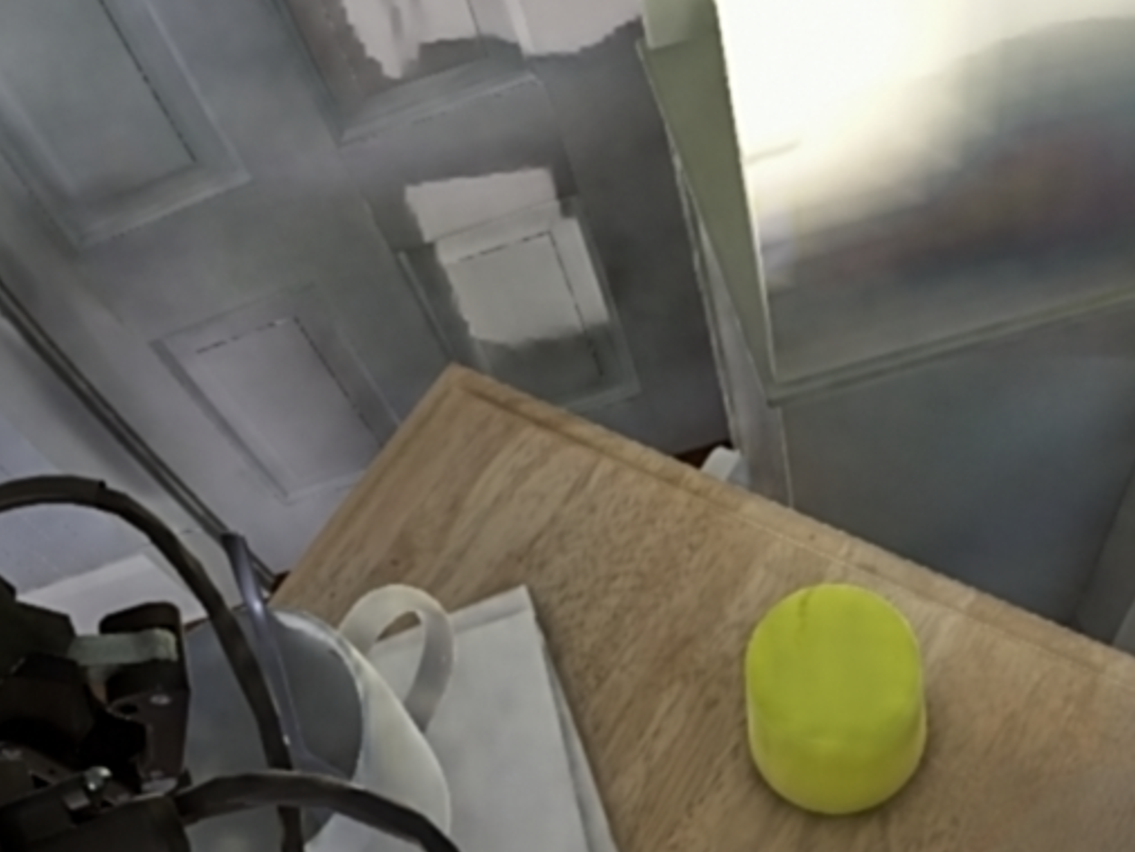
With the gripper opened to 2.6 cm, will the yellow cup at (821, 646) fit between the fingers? no
